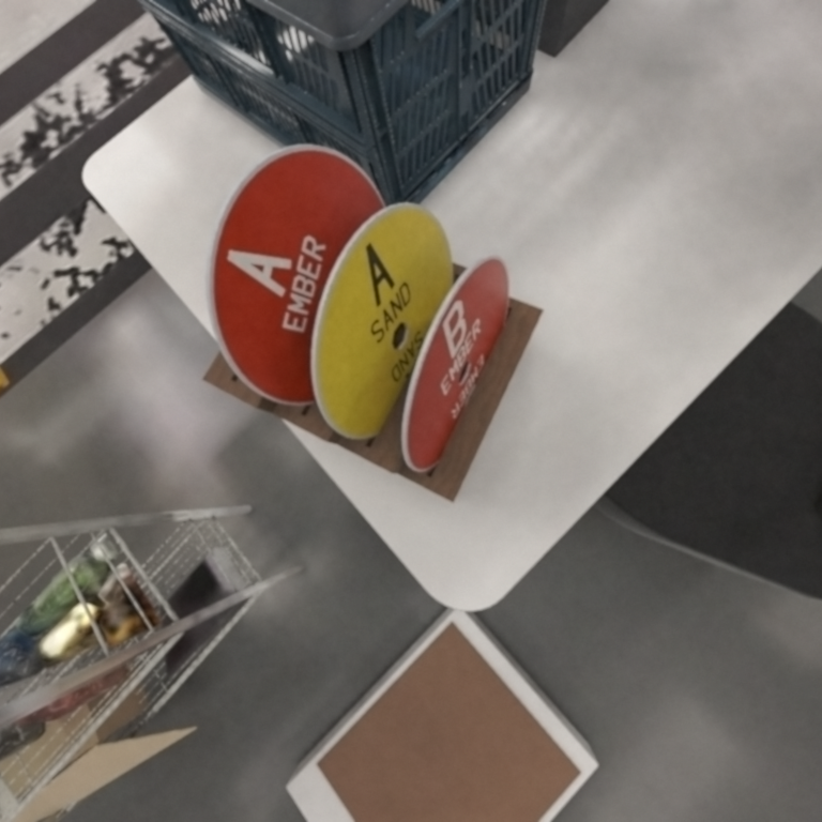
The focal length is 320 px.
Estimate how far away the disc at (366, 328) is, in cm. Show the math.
Physical size ≈ 10.6 cm
Edges: (323, 416), (426, 209)
Apparent size = √((426 - 323)² + (416 - 209)²) = 231 px
Depth = focal length × physical size / apparent size = 320 × 10.6 / 231 = 14.7 cm
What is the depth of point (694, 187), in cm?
26.8
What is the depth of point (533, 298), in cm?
26.3
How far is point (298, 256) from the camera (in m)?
0.138
